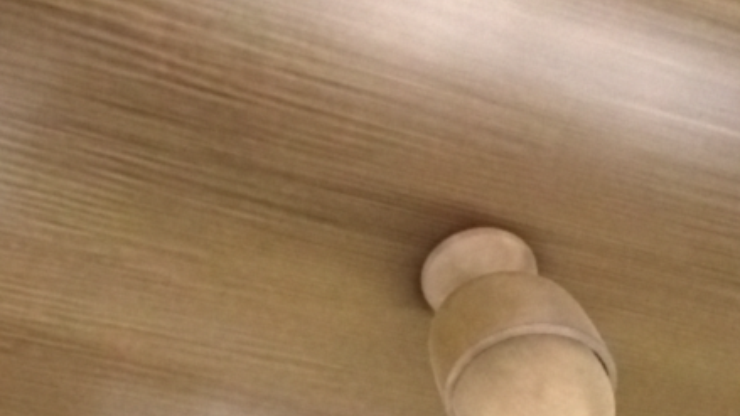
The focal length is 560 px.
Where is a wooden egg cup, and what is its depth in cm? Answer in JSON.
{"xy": [489, 304], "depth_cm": 15.8}
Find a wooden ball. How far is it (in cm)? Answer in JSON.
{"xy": [567, 398], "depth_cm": 13.7}
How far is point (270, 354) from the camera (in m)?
0.225
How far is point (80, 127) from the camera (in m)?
0.186
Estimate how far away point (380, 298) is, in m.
0.213
